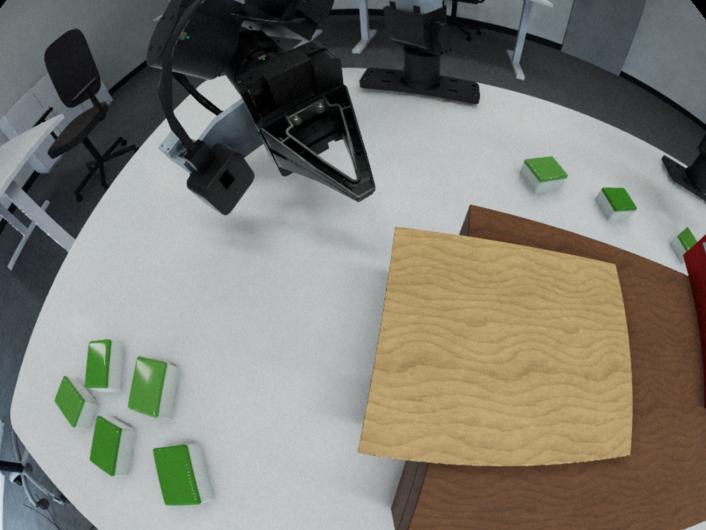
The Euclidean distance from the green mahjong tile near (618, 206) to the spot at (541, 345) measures 29.1 centimeters.
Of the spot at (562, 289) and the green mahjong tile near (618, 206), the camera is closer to the spot at (562, 289).
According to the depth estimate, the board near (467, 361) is 14.3 centimeters from the camera.
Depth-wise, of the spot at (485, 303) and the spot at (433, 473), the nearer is the spot at (433, 473).
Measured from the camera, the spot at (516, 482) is 11.3 centimeters away.
